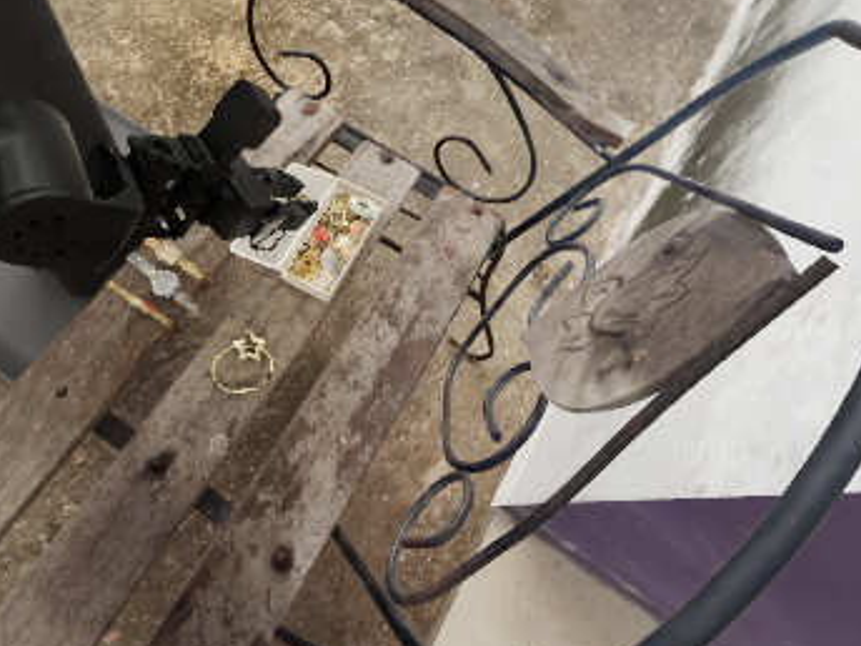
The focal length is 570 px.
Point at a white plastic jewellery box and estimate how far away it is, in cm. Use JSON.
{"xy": [324, 186], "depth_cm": 74.3}
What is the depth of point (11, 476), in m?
0.58
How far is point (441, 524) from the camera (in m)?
1.03
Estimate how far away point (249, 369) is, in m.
0.65
